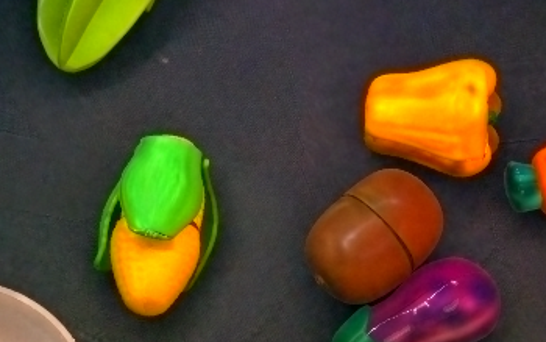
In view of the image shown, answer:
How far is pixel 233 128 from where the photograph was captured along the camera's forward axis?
1.036m

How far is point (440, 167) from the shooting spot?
101.6 centimetres

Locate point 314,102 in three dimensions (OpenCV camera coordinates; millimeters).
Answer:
(19, -31, 1046)

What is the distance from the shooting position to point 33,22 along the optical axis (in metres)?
1.049

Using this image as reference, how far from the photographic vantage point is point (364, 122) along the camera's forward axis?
104.4 cm

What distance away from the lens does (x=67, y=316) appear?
98.8cm

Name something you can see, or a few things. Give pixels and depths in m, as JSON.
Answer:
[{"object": "purple toy eggplant", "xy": [445, 291], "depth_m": 0.971}, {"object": "brown toy kiwi", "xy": [423, 216], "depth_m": 0.981}, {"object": "yellow toy bell pepper", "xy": [400, 114], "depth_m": 1.011}]

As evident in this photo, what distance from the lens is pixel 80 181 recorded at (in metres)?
1.017

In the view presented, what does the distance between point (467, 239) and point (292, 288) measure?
0.082 meters

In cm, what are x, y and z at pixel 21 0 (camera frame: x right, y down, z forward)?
(-11.4, -7.7, 105.3)

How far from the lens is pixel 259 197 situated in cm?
102.2

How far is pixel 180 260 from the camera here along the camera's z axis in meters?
0.968

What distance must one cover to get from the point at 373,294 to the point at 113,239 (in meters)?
0.112
